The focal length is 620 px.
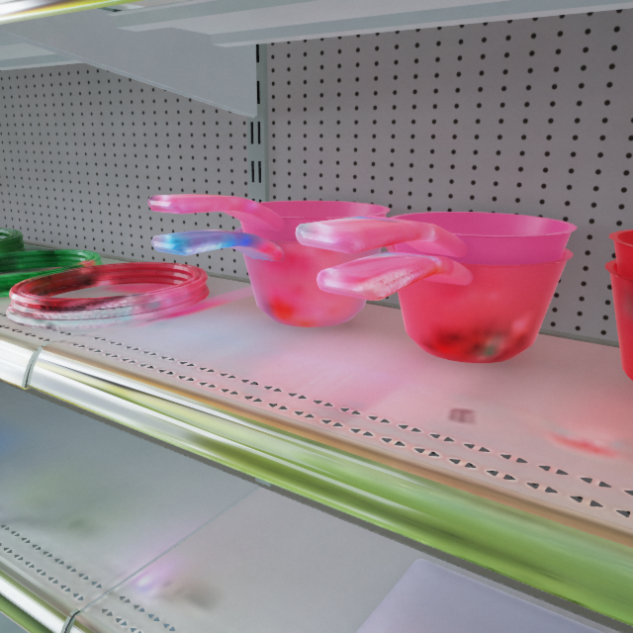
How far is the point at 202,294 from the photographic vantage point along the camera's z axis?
794mm

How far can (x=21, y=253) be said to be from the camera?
3.187 feet

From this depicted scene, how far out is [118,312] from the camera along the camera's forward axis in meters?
0.688

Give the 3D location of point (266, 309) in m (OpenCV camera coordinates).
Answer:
(-0.054, -0.008, 0.671)

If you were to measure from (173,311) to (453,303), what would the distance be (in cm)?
34.7

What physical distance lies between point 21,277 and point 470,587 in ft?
2.234

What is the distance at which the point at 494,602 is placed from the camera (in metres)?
0.695

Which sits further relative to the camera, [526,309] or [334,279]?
[526,309]

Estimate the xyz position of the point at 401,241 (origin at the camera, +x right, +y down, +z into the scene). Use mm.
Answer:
(55, -48, 401)

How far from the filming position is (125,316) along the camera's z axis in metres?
0.701

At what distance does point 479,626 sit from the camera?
0.661 m

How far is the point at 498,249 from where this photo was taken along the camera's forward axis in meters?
0.506

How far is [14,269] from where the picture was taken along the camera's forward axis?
96.7cm

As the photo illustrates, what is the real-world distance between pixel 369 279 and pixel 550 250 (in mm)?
251

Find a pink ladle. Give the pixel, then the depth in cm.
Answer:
(502, 320), 53.3 cm

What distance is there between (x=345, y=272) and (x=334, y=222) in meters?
0.048

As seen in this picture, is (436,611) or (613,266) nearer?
(613,266)

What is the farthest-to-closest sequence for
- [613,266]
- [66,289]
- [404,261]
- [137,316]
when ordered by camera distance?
[66,289], [137,316], [613,266], [404,261]
